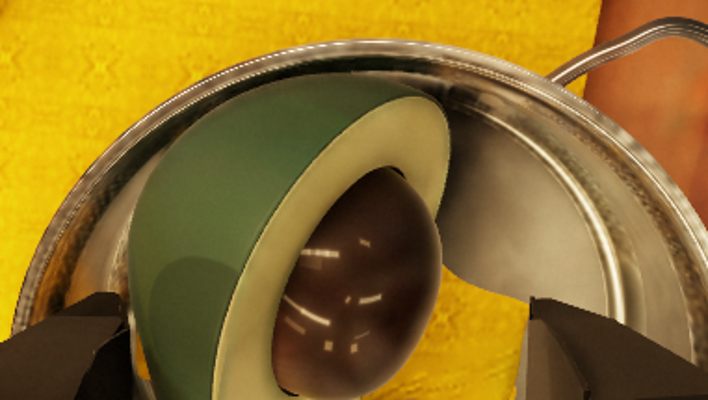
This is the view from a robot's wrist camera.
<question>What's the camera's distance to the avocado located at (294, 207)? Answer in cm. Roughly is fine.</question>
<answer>12</answer>
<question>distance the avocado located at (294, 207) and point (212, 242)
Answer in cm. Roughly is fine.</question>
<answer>1</answer>
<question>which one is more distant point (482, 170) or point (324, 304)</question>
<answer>point (482, 170)</answer>
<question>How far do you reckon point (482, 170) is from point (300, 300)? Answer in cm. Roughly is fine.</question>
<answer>5</answer>
